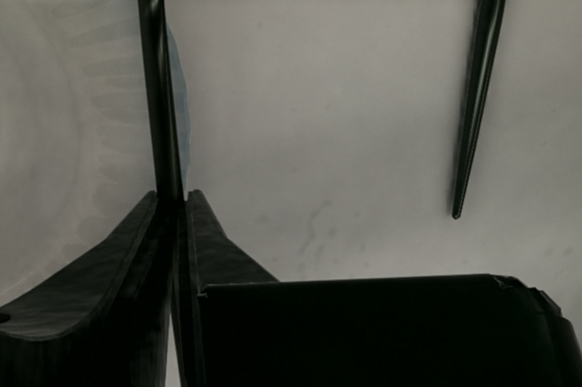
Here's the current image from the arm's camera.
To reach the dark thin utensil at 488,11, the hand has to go right.
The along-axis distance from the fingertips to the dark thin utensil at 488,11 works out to 3 in.
